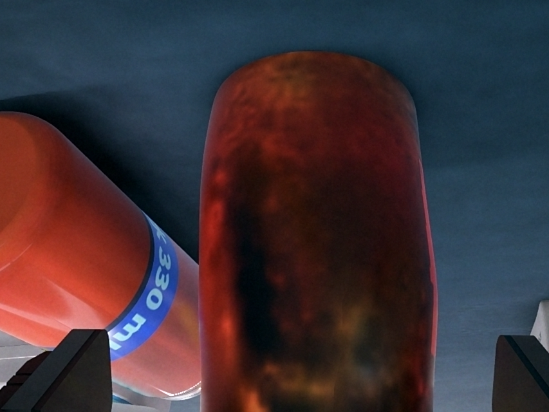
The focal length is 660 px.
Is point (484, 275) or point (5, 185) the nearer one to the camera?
point (5, 185)

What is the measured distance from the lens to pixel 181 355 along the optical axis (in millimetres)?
247

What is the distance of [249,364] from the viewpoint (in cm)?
13.9

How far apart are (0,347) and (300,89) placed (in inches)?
10.19

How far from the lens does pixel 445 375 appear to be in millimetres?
455

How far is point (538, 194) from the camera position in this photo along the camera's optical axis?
0.227 m

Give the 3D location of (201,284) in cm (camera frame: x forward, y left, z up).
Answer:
(16.3, 1.8, -1.9)

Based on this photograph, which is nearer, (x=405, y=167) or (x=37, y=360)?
(x=37, y=360)

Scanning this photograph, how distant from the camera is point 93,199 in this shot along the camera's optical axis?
0.614ft

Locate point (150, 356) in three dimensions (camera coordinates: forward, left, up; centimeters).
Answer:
(23.5, 4.4, -5.4)

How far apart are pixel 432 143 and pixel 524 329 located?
20.0 cm

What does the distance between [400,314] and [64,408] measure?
7.0 cm

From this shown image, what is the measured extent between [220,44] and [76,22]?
35 mm

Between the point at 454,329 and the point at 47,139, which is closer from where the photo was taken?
the point at 47,139

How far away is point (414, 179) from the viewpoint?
16.3 cm

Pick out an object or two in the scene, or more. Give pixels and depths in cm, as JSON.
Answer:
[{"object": "squeeze bottle", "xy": [351, 207], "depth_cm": 14.7}]

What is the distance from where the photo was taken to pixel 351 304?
5.40 inches

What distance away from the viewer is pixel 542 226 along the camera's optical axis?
0.817ft
